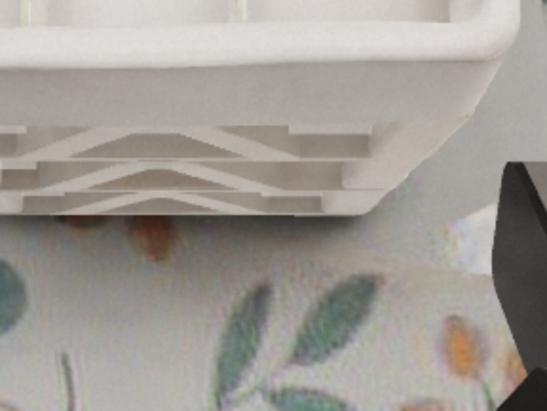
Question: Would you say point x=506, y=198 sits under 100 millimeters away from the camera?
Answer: no

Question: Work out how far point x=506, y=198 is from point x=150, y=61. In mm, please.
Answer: 95 millimeters

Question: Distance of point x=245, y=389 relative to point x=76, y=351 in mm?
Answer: 65 millimeters

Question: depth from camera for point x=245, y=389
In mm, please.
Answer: 485 millimeters

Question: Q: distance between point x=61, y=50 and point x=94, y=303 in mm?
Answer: 237 millimeters

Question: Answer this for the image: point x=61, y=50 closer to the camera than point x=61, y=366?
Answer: yes

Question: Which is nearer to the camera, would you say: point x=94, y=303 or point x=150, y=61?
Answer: point x=150, y=61

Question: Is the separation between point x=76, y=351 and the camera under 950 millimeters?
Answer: yes

